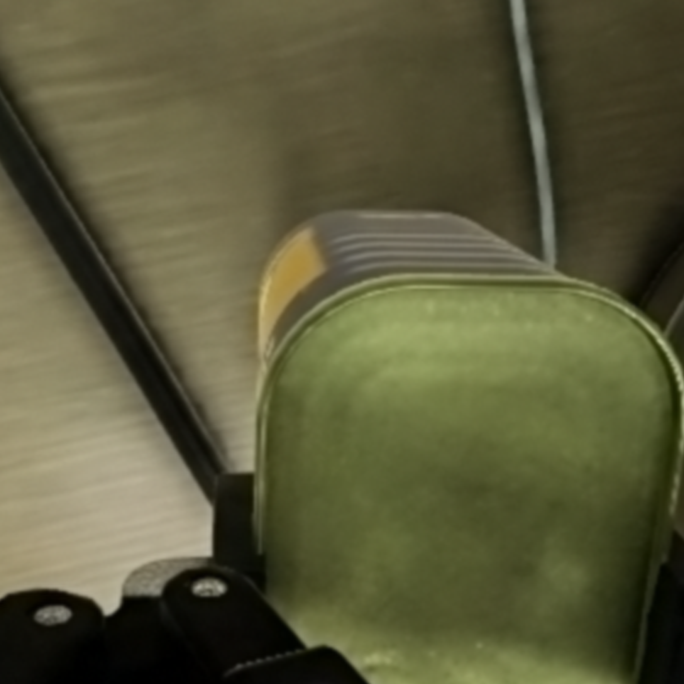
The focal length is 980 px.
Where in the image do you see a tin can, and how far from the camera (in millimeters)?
[306, 269], 157 millimeters

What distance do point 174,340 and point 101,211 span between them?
0.041 meters

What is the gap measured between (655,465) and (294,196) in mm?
151

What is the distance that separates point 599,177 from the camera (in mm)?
273

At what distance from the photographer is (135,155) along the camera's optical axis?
0.258 m

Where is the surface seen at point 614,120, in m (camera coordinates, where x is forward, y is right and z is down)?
(0.269, 0.071, -0.059)

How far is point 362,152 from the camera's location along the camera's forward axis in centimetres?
26.4

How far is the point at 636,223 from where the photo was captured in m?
0.278

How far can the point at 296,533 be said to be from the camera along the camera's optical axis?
5.29 inches

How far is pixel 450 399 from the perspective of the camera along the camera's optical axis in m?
0.131

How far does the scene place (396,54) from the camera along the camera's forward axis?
10.19 inches

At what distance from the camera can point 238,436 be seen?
0.282 meters

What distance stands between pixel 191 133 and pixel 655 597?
0.171m

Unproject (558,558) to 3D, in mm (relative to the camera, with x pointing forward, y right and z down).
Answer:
(139, 30, 30)
